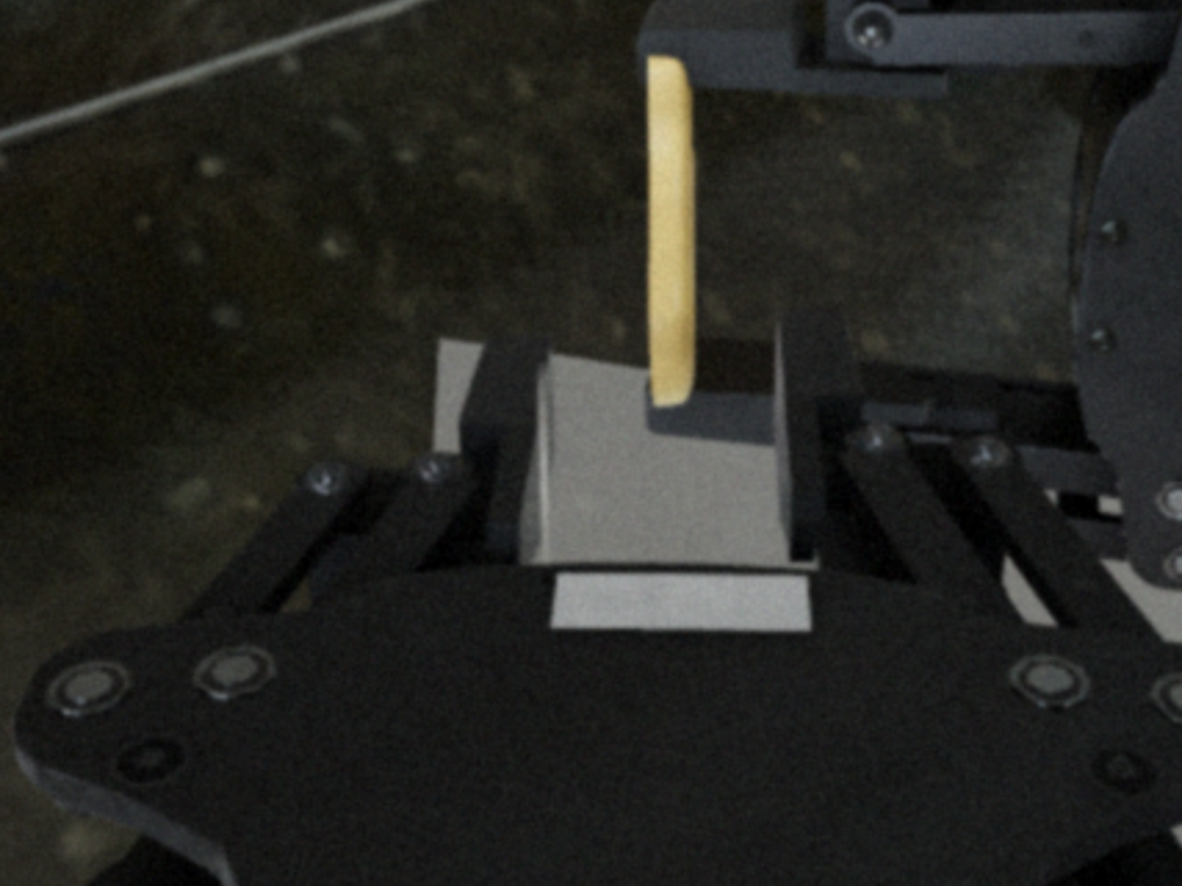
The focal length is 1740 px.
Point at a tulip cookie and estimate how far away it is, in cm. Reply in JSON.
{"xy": [682, 325], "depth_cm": 21.3}
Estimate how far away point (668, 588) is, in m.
0.138
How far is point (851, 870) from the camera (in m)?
0.111
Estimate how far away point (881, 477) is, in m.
0.161
